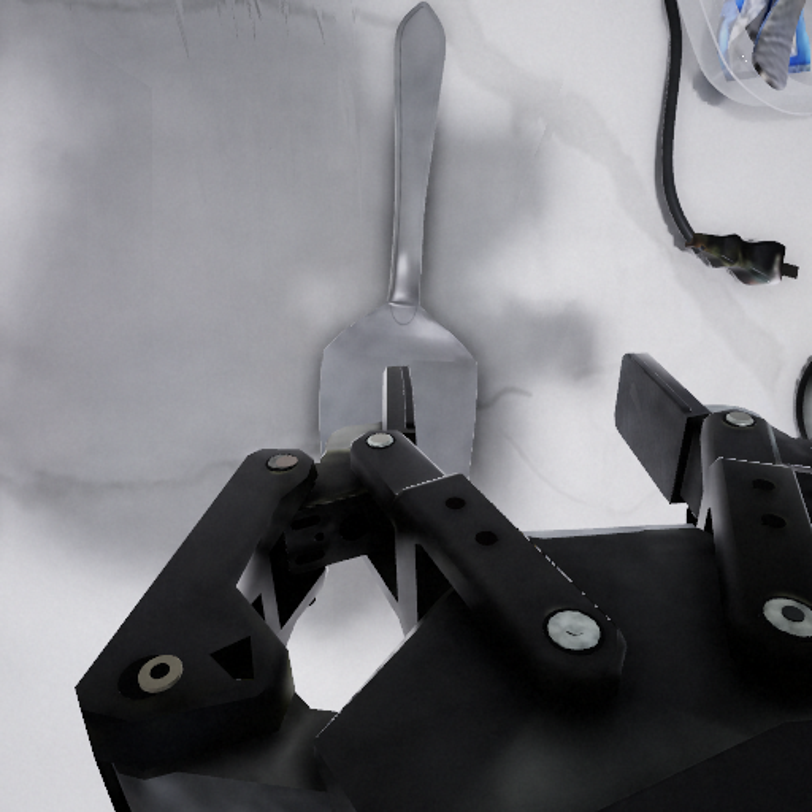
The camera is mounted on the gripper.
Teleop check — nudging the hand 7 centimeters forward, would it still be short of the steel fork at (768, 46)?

yes

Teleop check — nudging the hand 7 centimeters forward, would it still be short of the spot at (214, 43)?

yes

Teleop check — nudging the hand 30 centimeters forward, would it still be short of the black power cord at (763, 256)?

no

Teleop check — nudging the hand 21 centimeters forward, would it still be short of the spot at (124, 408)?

no

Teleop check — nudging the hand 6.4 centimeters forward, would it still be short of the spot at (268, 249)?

yes

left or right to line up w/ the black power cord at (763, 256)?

right

